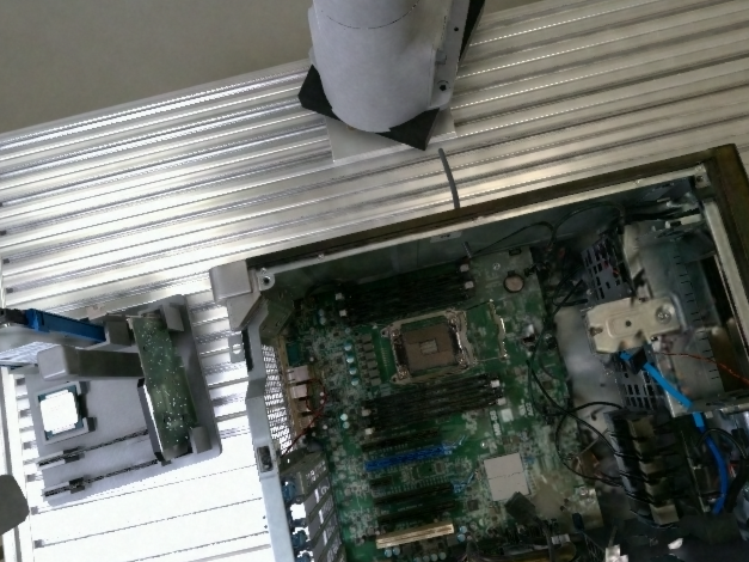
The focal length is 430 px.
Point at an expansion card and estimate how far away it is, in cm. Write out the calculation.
Location: (169, 405)
Opposite edges: (125, 315), (187, 442)
Size in pixels = sqrt((187 - 125)^2 + (442 - 315)^2) = 141 px
True size ≈ 15.4 cm
Distance from the camera = focal length * true size / size in pixels = 430 * 15.4 / 141 = 47.0 cm
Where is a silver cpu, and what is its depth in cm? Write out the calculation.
Location: (63, 415)
Opposite edges: (56, 391), (65, 432)
Size in pixels = sqrt((65 - 56)^2 + (432 - 391)^2) = 42 px
True size ≈ 5.1 cm
Distance from the camera = focal length * true size / size in pixels = 430 * 5.1 / 42 = 52.2 cm
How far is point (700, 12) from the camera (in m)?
0.562
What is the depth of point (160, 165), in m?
0.587
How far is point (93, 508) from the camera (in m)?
0.526
